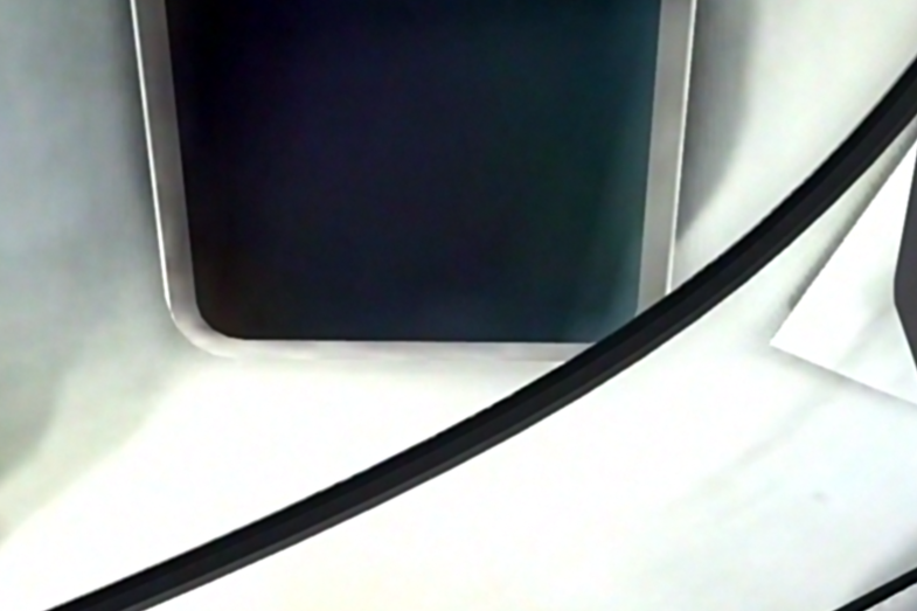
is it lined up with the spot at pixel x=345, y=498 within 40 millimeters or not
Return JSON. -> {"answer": false}
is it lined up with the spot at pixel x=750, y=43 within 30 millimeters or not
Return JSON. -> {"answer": false}
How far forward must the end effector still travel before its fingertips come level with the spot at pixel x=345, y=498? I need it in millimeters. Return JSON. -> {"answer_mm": 44}
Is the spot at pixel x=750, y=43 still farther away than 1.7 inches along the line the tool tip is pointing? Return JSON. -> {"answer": true}
